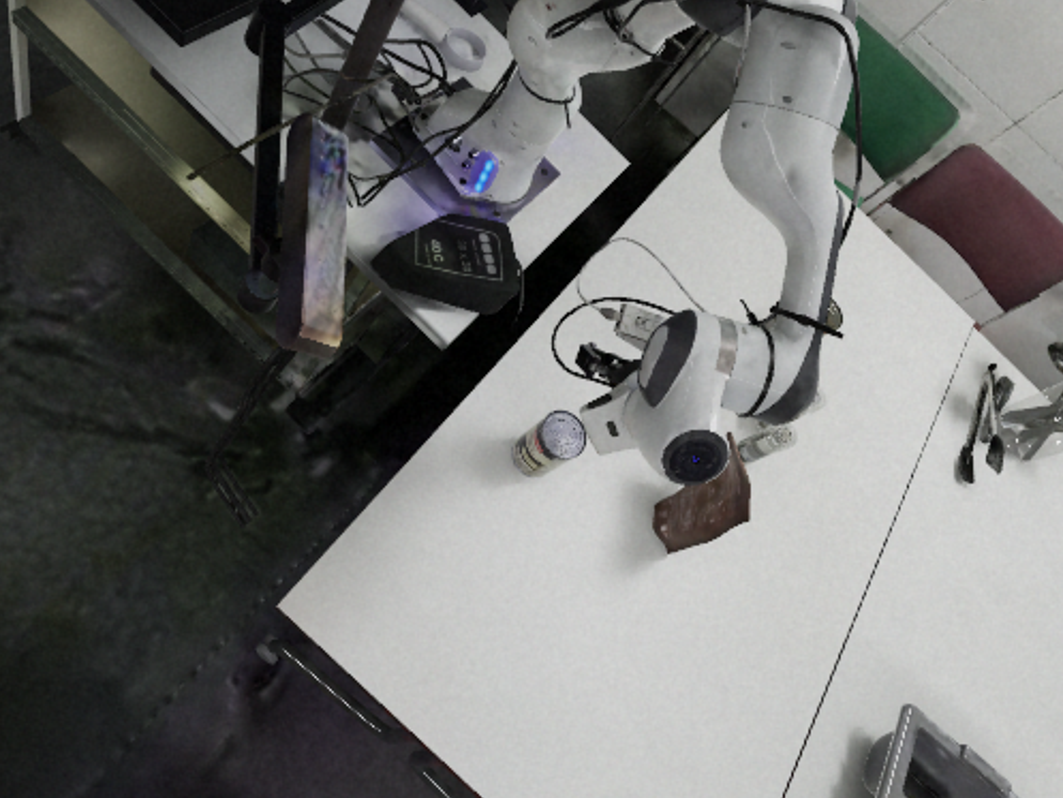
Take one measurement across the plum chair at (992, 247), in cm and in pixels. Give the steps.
Actual span ≈ 47.5 cm
Edges: (922, 174), (1039, 296)
Span in pixels = √((1039 − 922)² + (296 − 174)²) = 169 px
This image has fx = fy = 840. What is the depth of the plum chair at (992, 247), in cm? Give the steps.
Distance = focal length × actual span / span in pixels = 840 × 47.5 / 169 = 236.1 cm
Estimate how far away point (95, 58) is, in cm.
158.5
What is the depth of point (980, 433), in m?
1.796
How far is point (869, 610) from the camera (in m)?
1.473
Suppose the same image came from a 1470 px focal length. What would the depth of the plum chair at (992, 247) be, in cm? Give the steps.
Distance = focal length × actual span / span in pixels = 1470 × 47.5 / 169 = 413.2 cm
